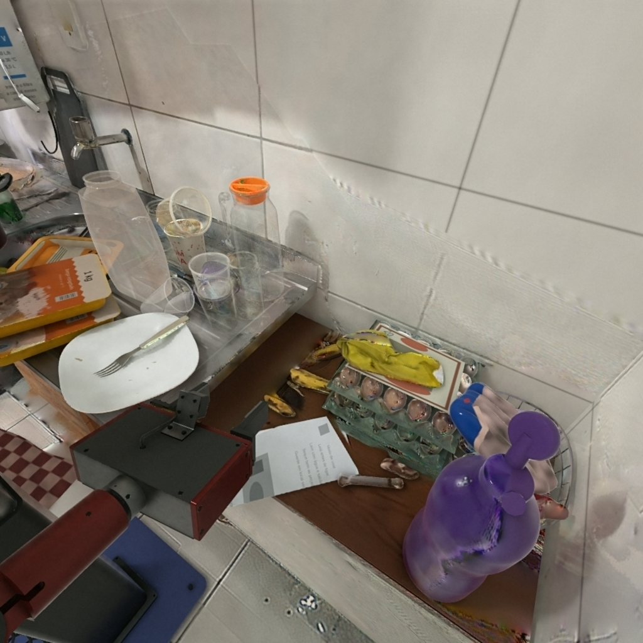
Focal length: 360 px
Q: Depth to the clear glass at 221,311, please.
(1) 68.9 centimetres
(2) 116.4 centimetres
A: 1
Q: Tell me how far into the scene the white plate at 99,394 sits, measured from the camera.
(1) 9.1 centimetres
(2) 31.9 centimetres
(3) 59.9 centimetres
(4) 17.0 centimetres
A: 3
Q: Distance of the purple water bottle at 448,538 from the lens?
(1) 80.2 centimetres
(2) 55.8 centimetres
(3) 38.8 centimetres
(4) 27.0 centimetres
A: 3
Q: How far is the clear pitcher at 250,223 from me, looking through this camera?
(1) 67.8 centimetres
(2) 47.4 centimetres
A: 1
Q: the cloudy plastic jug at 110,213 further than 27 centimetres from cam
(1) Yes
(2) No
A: 1
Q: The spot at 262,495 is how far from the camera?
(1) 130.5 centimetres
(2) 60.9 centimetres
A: 2
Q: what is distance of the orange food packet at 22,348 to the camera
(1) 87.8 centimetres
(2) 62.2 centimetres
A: 2
